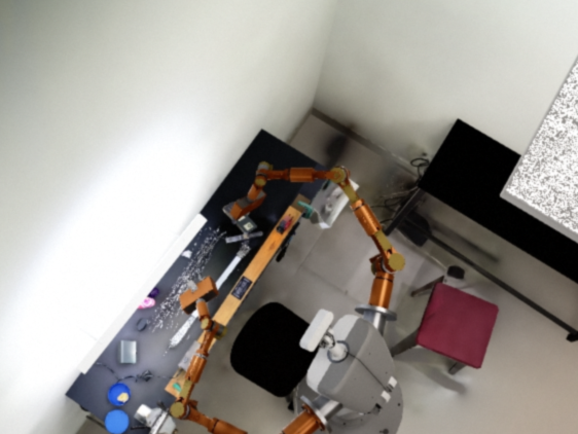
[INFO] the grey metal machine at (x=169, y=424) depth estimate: 8.4 feet
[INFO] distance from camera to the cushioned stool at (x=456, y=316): 10.6 feet
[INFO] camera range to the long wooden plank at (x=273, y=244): 9.4 feet
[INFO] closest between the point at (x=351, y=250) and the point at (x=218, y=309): the point at (x=218, y=309)
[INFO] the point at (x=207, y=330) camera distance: 8.1 feet
